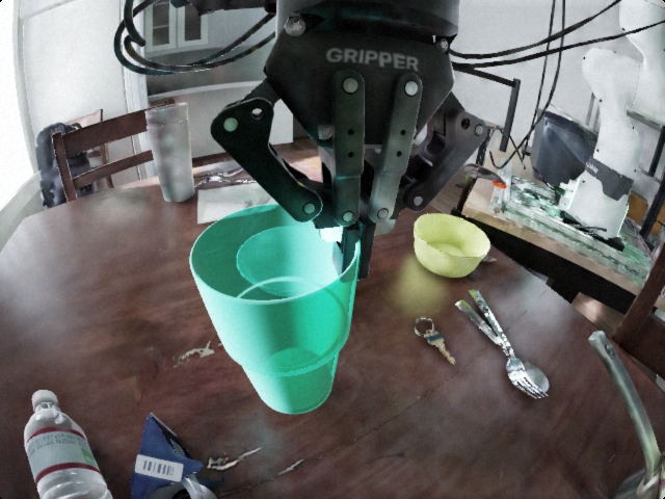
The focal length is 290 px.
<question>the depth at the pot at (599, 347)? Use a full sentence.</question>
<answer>The distance between the lens and the pot at (599, 347) is 6.1 inches.</answer>
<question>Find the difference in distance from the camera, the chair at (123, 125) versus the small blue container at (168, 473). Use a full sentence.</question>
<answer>Along the optical axis, the chair at (123, 125) lies beyond the small blue container at (168, 473) by 20.7 inches.</answer>
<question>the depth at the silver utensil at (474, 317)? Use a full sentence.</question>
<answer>The z-distance from the camera to the silver utensil at (474, 317) is 12.3 inches.</answer>
